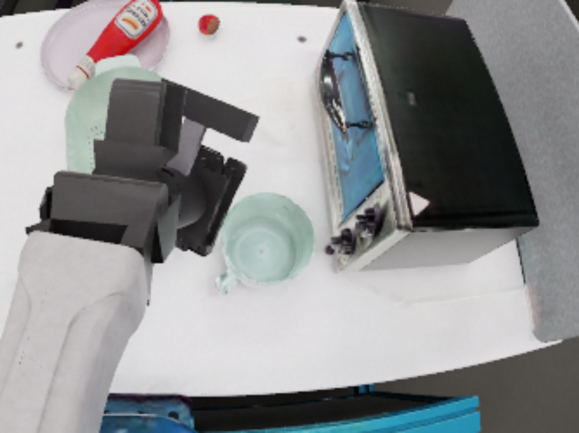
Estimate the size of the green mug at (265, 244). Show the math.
Physical span ≈ 13.3 cm
Opposite edges: (265, 192), (265, 287)
Span in pixels = 287 - 192 = 95 px
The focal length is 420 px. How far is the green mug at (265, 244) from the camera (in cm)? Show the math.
Depth = focal length × physical span / span in pixels = 420 × 13.3 / 95 = 58.8 cm
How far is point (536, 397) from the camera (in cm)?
107.8
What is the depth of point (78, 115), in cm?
63.5
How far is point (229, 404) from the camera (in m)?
1.051
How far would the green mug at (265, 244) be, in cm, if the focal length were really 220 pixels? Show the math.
Depth = focal length × physical span / span in pixels = 220 × 13.3 / 95 = 30.8 cm
